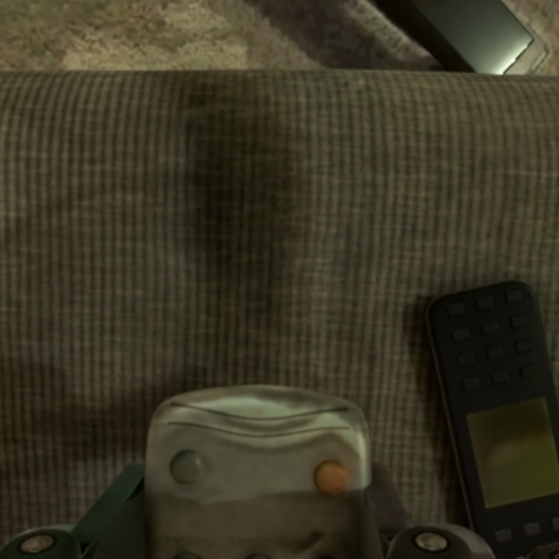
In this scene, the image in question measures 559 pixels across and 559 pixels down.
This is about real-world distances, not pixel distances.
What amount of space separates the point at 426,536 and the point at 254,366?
21.0cm

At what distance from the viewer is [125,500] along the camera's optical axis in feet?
0.361

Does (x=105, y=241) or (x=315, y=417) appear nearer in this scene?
(x=315, y=417)

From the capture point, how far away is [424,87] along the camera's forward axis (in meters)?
0.299

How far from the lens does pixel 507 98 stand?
0.293m

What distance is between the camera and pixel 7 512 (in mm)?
301

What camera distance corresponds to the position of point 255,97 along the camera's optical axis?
29.8cm

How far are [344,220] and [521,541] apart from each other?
178 mm

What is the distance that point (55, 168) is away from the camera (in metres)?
0.297

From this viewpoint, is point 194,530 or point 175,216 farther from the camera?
point 175,216

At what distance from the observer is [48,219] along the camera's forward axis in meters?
0.298

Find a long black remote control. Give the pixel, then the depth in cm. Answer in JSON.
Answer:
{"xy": [504, 468], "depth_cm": 27.2}

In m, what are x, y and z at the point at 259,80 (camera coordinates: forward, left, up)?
(0.306, 0.010, 0.102)

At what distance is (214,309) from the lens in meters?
0.294

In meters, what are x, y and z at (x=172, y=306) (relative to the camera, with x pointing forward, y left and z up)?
(0.295, 0.053, -0.014)

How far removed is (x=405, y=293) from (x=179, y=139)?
0.446 feet

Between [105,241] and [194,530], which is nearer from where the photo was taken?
[194,530]

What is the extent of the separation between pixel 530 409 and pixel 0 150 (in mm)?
289
